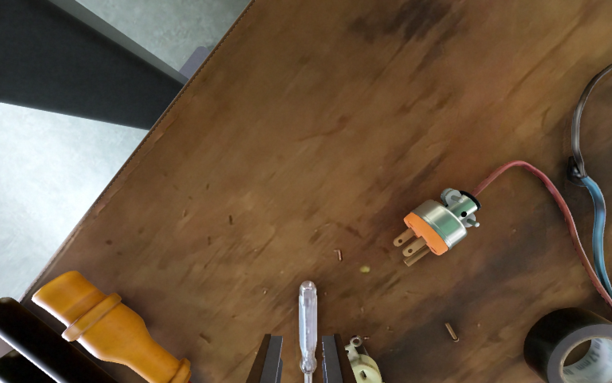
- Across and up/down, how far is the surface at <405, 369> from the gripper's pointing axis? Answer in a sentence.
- The alignment correction needed for the surface at <405, 369> in the tool frame is 8.6 centimetres to the right and 4.6 centimetres down.
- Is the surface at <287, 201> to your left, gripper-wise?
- yes
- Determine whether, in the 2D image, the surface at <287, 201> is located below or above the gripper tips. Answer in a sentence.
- The surface at <287, 201> appears above the gripper tips in the 2D image.
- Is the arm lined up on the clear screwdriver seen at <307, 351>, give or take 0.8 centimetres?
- no
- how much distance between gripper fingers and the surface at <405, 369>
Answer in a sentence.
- The gap from the gripper tips to the surface at <405, 369> is around 10.6 centimetres.
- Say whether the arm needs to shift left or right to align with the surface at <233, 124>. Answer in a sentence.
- From the hand's current position, the surface at <233, 124> is to the left.
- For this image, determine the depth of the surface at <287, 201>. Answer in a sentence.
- Looking through the camera, the surface at <287, 201> is about 15.3 centimetres away.
